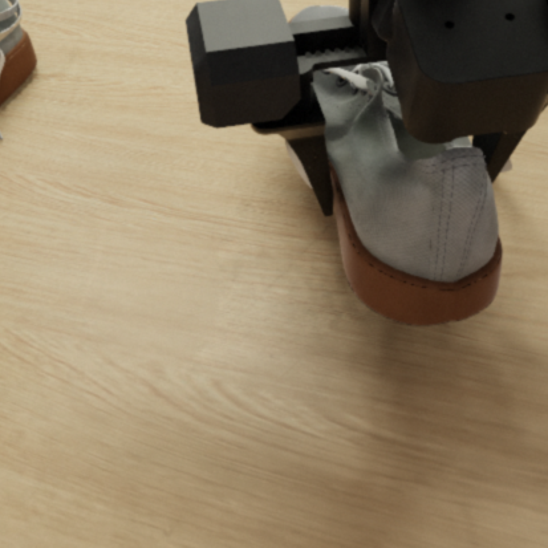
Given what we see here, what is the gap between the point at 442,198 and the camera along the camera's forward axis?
0.298 meters

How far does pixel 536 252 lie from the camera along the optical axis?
1.414 feet

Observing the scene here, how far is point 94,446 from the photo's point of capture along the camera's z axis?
34.7 centimetres

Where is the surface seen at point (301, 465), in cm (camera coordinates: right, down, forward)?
(1.2, 8.0, 33.4)

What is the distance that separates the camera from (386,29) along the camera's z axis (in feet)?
0.913

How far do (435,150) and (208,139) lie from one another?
17.9cm

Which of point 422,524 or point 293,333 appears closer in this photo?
point 422,524

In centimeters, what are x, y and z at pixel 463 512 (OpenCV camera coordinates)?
(7.4, 9.4, 31.4)

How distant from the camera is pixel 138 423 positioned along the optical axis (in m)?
0.355

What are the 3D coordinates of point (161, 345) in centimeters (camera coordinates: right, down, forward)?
(-5.5, 3.5, 39.2)

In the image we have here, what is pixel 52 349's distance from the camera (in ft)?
1.292

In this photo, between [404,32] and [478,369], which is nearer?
[404,32]

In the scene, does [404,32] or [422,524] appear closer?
[404,32]

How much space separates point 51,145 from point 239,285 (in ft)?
0.664

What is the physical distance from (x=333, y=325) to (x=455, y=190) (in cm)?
12.2

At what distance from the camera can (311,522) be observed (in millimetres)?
314

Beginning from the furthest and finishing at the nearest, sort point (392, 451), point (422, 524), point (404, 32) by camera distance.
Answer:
point (392, 451), point (422, 524), point (404, 32)

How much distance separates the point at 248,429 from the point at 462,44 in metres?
0.184

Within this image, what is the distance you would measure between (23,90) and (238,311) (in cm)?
30.6

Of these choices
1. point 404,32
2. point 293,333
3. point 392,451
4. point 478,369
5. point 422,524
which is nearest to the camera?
point 404,32

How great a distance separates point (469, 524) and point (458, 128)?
15.2 cm

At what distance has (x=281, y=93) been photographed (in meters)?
0.303

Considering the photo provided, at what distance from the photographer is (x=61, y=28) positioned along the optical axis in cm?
69.0
